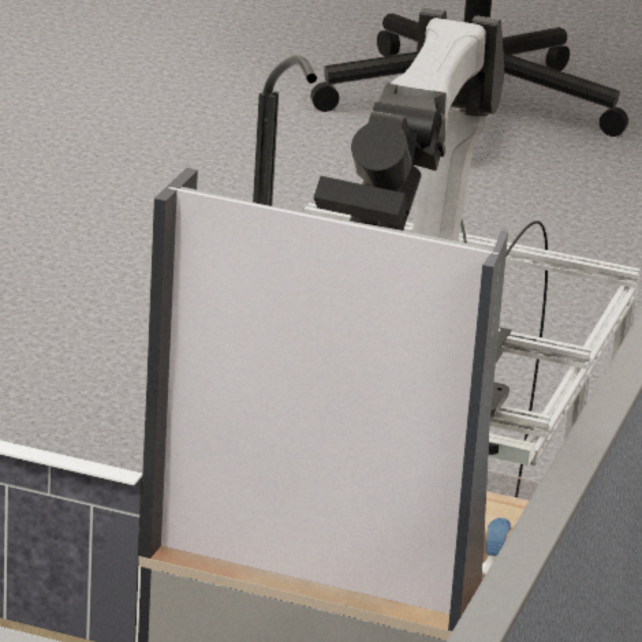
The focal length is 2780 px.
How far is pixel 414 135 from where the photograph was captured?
2.871m

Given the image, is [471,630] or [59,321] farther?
[59,321]

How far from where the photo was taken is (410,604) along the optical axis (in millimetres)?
2857

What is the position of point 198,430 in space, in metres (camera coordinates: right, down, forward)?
(-0.126, 0.113, 2.858)

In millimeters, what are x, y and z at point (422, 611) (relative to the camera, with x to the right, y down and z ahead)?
(104, 298, 2848)

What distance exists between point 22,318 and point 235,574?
191.1 centimetres

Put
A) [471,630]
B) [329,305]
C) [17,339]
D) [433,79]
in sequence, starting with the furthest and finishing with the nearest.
1. [17,339]
2. [433,79]
3. [329,305]
4. [471,630]

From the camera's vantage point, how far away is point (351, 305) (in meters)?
2.738

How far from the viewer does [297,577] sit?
2.891 metres

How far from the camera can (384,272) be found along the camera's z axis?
271.1 cm

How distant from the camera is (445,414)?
9.030 feet

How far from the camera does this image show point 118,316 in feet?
15.642

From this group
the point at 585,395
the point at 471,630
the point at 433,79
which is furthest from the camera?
the point at 585,395

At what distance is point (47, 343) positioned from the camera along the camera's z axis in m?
4.658

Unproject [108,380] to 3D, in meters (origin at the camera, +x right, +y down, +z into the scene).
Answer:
(-0.348, 0.097, 4.553)

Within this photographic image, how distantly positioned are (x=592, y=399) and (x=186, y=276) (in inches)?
16.74

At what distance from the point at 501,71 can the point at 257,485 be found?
0.608m

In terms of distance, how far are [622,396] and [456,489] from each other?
7.52 inches

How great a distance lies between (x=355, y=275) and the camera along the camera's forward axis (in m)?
2.723

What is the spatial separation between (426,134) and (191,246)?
0.296 m

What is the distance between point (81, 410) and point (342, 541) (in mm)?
1653

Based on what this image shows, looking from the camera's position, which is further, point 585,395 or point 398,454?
point 585,395
